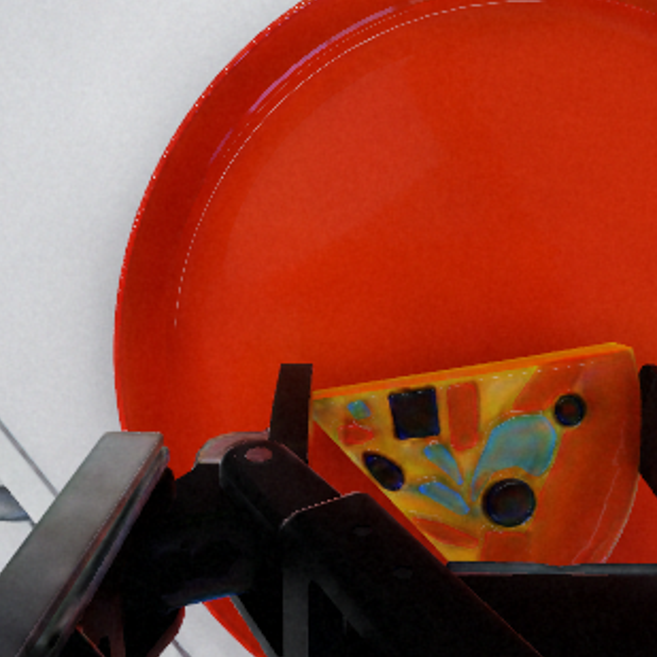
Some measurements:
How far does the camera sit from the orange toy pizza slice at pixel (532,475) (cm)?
15.9 centimeters

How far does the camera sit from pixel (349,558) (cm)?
8.8 centimeters

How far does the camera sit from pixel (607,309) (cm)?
18.6 centimeters

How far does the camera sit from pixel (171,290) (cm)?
18.5 centimeters

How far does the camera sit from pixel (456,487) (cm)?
16.0 centimeters

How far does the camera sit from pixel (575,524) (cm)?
15.8 centimeters

